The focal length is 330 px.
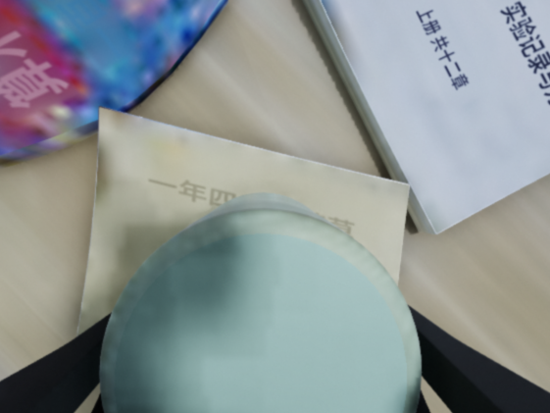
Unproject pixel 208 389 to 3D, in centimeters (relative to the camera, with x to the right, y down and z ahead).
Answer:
(-1.3, 3.6, 6.7)

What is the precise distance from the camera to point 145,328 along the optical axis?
66mm

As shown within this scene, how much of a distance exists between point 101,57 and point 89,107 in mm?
32

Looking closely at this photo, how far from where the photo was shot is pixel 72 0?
19.2cm

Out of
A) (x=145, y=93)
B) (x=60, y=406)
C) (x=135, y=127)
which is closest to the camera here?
(x=60, y=406)

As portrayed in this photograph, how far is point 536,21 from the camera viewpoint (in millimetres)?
201

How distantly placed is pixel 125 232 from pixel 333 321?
0.154 meters

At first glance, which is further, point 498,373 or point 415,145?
point 415,145

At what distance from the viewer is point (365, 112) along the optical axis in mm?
205

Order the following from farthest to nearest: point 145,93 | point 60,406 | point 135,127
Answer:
point 145,93 → point 135,127 → point 60,406

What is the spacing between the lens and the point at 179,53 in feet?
0.669

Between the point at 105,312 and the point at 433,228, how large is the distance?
0.194 m

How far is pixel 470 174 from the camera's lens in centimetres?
19.9

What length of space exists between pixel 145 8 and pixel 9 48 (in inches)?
3.11

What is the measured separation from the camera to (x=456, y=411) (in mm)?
65

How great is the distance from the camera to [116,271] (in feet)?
0.615

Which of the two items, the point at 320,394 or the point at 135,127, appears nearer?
the point at 320,394

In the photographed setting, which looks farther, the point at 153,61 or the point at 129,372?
the point at 153,61

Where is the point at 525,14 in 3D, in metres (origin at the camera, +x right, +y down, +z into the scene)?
(0.151, -0.116, 0.200)

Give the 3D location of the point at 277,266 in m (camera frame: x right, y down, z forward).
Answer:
(0.001, 0.012, 0.067)

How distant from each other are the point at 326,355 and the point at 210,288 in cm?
2.7

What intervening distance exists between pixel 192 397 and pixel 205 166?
0.452 ft

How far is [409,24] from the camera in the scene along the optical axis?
197 mm
